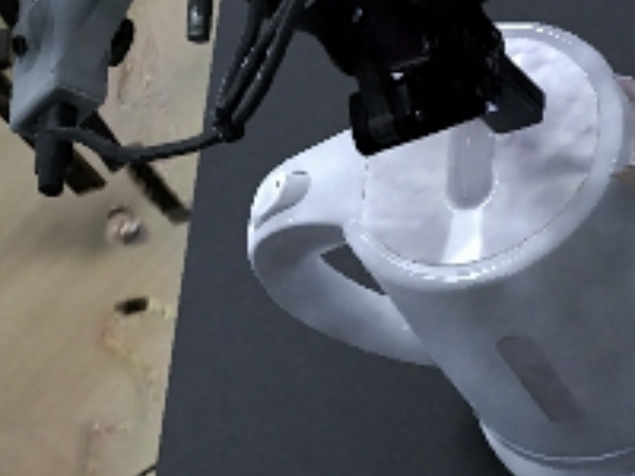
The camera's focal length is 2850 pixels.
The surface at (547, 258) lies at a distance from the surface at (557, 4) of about 12.6 inches.
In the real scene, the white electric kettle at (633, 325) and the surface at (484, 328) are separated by 2.5 inches, point to point.
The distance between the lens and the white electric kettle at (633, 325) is 44.3 inches.
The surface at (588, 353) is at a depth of 44.3 inches.
